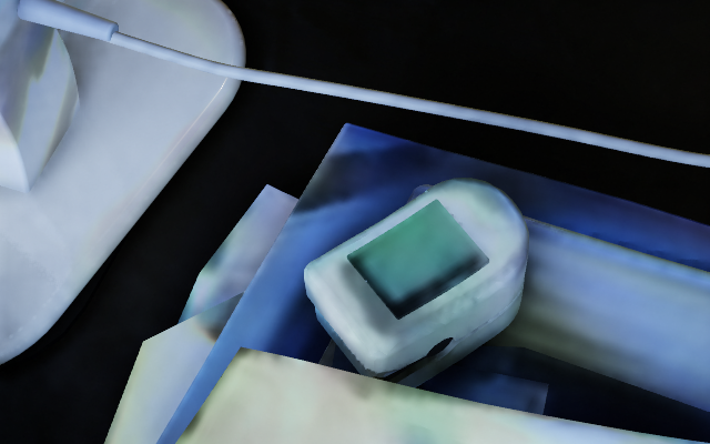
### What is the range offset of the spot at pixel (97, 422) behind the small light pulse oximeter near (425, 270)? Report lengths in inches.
3.1 in

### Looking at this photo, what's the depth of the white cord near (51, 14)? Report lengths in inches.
18.4 in

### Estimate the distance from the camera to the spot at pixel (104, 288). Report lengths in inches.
20.6 in

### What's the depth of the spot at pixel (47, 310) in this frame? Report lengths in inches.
20.0 in

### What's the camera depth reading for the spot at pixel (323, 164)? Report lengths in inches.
19.0 in

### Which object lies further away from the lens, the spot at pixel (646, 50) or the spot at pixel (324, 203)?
The spot at pixel (646, 50)

